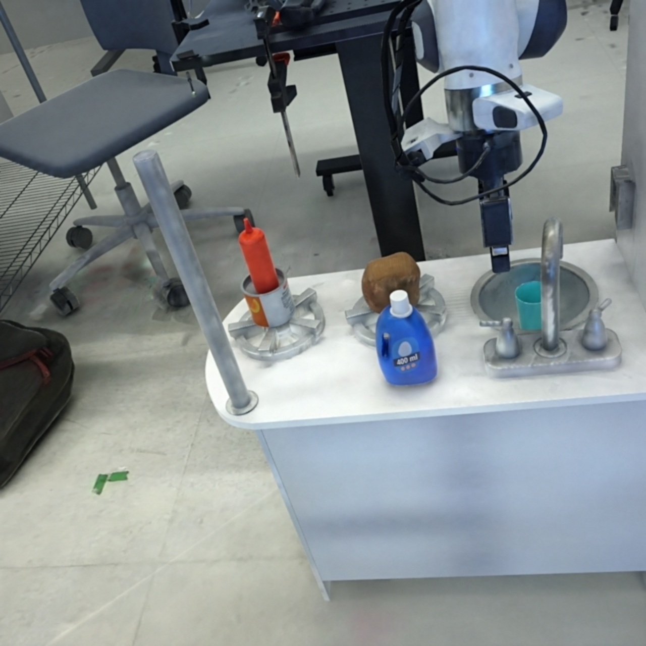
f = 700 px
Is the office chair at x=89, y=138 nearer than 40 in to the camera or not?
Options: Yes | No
No
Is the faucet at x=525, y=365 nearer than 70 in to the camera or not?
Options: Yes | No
Yes
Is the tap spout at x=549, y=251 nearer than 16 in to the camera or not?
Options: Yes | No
No
